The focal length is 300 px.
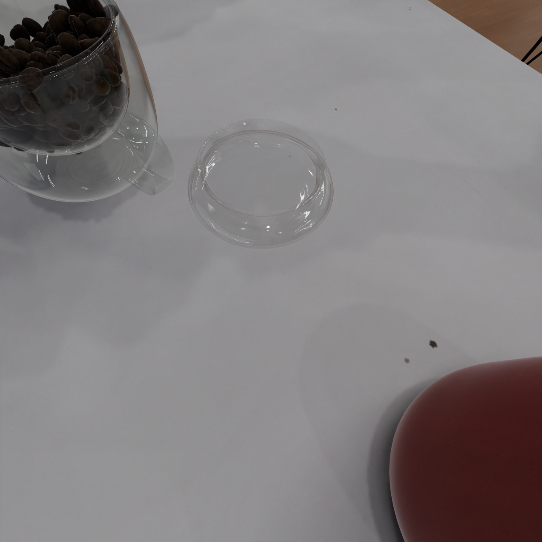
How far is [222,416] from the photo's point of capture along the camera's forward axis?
0.137 metres

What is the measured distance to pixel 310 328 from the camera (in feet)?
0.516

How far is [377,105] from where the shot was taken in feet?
0.786

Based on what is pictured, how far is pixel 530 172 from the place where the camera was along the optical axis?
0.706 feet

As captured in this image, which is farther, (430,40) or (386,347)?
(430,40)

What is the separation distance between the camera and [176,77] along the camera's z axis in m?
0.243

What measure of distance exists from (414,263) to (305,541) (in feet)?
0.477

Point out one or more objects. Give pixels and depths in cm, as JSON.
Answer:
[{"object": "clear coffee cup", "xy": [52, 119], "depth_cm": 12.0}, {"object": "clear disc", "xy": [245, 177], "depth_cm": 19.8}]

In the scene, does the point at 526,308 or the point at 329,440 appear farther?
the point at 526,308

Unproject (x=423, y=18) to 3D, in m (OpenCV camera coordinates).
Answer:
(0.154, -0.255, 0.303)

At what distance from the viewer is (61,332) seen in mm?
150

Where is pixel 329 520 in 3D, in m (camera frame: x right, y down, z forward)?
(0.024, 0.102, 0.123)

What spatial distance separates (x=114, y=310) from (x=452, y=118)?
278mm

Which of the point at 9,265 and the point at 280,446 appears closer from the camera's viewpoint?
the point at 280,446

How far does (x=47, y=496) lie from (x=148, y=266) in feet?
0.353

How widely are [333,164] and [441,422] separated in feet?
0.550

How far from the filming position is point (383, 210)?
194 millimetres

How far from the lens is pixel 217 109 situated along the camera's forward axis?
0.228 metres
